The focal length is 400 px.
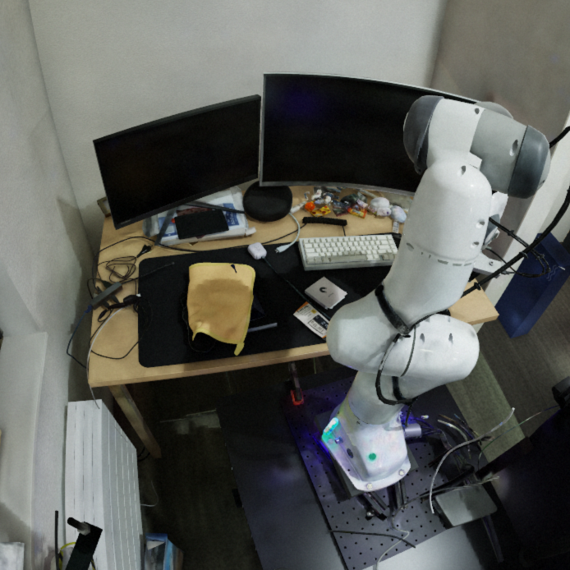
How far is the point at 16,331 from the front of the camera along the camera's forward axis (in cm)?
95.6

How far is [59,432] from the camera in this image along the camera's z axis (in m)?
0.973

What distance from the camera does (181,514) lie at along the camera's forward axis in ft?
4.450

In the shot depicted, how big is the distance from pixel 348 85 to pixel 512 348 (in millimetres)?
1701

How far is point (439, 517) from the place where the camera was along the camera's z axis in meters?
0.770

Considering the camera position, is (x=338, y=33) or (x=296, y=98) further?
(x=338, y=33)

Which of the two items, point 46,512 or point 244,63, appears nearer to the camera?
point 46,512

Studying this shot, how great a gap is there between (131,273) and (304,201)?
67.3cm

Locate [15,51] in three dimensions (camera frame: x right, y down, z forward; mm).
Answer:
(-755, -671, 828)

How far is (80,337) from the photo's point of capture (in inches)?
53.00

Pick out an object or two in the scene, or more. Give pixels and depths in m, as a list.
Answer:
- smaller monitor (133, 162): 1.034 m
- yellow cloth (219, 291): 1.077 m
- white keyboard (338, 253): 1.252 m

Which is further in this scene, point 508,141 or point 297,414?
point 297,414

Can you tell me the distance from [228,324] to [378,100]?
2.703 feet

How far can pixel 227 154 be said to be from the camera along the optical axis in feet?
4.014

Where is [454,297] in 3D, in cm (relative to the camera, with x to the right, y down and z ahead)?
(23.1, 1.7, 51.6)

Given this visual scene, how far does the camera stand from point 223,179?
4.224 feet

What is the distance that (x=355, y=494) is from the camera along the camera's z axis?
2.489 feet

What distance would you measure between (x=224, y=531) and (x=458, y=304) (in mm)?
1175
